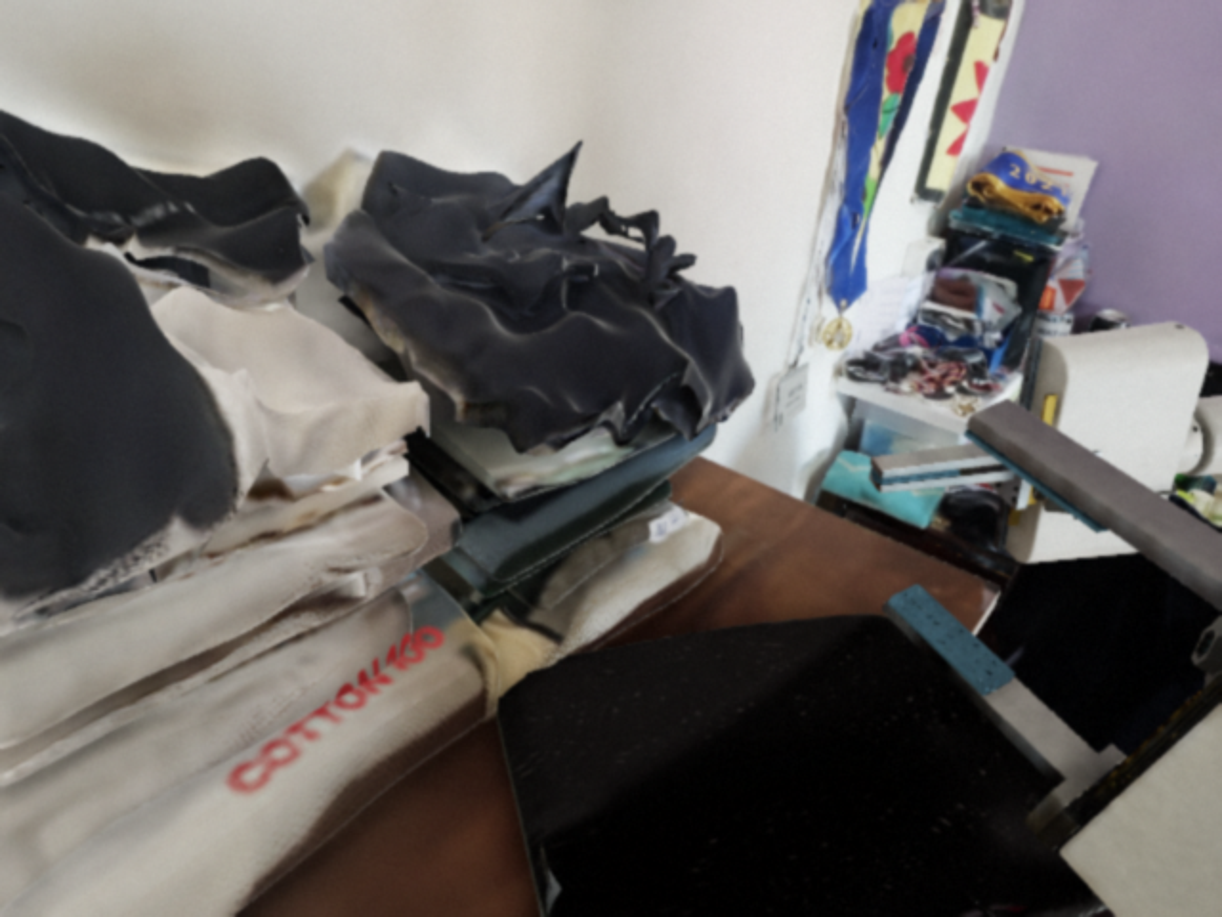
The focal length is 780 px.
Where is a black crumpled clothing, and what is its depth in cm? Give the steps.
Position in the image: (594, 352)
Edges: (378, 153), (649, 418)
Size in pixels = sqrt((649 - 378)^2 + (418 - 153)^2) = 379 px
Physical size ≈ 22.3 cm
Depth = focal length * physical size / size in pixels = 780 * 22.3 / 379 = 45.9 cm
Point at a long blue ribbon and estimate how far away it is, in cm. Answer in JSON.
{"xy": [879, 98], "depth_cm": 88.9}
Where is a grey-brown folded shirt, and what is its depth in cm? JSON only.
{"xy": [663, 520], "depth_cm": 56.2}
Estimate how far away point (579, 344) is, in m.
0.423
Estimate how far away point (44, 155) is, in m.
0.318
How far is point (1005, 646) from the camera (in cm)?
92.9
